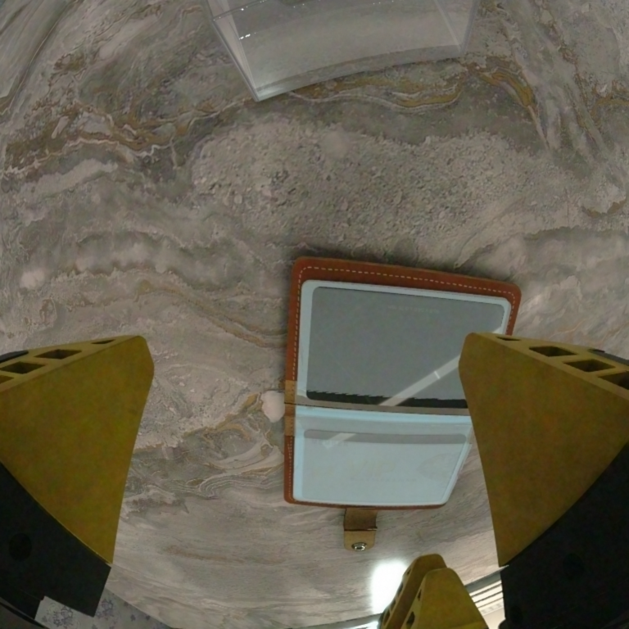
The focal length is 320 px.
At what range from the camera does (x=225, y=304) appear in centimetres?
14.6

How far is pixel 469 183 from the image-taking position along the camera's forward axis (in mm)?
121

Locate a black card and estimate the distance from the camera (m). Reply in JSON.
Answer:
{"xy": [438, 404], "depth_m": 0.143}

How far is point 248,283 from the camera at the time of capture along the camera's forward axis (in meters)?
0.14

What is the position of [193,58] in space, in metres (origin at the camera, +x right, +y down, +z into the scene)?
(-0.056, -0.120, 0.110)

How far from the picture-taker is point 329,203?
12.9cm

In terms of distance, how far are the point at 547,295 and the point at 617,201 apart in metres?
0.07

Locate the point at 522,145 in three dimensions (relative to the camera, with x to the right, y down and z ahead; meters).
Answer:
(0.095, -0.077, 0.112)

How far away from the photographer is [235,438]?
0.559 ft

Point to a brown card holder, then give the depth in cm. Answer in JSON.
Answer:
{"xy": [410, 446], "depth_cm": 14.9}

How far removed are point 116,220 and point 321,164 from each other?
10.4 centimetres

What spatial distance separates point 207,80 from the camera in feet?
0.37

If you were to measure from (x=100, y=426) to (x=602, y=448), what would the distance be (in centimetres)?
10.0

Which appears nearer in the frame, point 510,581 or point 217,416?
point 510,581

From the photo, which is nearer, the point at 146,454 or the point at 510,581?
the point at 510,581

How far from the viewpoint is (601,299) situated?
0.424ft

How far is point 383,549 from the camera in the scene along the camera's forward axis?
0.650 feet

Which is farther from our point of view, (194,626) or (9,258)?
(194,626)

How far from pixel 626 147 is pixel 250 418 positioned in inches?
10.36
